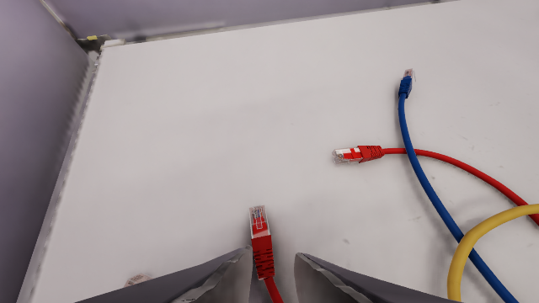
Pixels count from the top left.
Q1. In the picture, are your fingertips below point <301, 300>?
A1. no

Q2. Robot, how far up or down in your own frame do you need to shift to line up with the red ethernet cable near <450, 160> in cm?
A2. 1.1cm up

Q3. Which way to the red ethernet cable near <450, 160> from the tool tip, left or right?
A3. right

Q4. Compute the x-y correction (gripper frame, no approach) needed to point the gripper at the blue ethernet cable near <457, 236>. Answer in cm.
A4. 11.9cm right; 2.1cm down

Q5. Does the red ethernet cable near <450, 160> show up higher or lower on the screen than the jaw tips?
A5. higher

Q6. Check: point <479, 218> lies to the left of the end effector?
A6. no

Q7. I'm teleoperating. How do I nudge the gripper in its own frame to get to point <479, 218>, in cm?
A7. 15.6cm right; 2.3cm down; 4.5cm forward

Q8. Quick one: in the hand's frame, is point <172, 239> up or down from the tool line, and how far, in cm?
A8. 3.0cm down

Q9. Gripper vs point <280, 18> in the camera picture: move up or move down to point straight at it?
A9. up

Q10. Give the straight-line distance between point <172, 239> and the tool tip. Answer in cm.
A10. 8.1cm

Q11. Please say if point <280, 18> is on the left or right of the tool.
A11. right

